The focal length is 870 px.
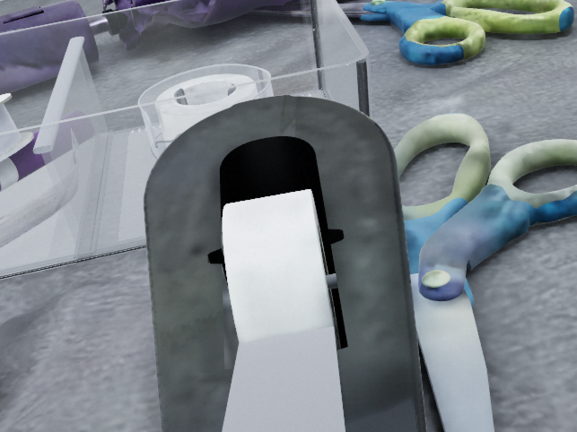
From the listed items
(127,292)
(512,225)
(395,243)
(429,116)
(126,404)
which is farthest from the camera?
(429,116)

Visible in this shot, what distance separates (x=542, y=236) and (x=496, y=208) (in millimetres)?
18

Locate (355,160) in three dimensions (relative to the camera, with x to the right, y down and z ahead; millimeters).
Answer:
(17, -14, 214)

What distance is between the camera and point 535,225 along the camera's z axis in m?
0.28

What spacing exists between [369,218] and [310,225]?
0.063 ft

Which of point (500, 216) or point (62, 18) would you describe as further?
point (62, 18)

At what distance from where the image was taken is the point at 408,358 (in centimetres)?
16.5

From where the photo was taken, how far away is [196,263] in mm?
196

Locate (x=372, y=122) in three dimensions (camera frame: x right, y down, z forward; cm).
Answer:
(2.2, -2.4, 22.6)

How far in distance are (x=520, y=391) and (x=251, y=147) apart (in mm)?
93

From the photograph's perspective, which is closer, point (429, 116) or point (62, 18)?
point (429, 116)

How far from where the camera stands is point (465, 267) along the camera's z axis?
10.05 inches

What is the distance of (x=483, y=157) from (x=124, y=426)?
157 millimetres

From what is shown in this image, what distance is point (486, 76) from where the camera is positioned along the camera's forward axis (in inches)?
15.95

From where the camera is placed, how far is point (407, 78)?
417mm

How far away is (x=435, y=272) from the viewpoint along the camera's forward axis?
0.830ft

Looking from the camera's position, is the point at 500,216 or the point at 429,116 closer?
the point at 500,216

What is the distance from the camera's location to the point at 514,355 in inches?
9.06

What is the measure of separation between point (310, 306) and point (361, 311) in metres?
0.01

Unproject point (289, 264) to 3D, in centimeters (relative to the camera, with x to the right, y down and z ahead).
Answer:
(0.0, 1.0, 18.0)

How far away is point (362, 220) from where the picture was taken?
0.646 ft

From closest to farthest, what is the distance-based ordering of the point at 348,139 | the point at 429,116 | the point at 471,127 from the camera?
the point at 348,139 < the point at 471,127 < the point at 429,116

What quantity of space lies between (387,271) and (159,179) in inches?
2.71
